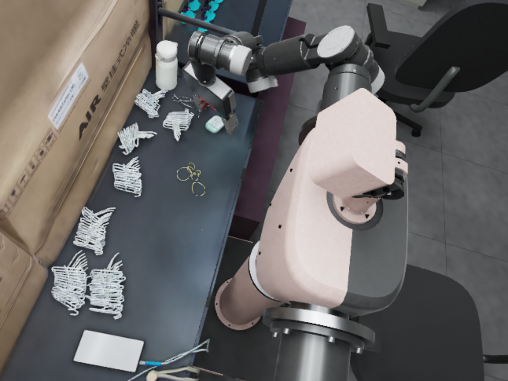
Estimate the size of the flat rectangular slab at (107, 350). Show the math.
True span ≈ 14.5 cm
Opposite edges: (77, 345), (141, 357)
Apparent span = √((141 − 77)² + (357 − 345)²) = 65 px
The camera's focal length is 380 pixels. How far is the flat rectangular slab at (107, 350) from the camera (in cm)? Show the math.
Depth = focal length × true span ÷ apparent span = 380 × 14.5 ÷ 65 = 84.8 cm
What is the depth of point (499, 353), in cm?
185.7
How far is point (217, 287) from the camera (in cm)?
148.0
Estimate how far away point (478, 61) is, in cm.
160.7
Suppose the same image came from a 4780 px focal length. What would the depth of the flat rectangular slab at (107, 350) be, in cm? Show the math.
Depth = focal length × true span ÷ apparent span = 4780 × 14.5 ÷ 65 = 1066.3 cm
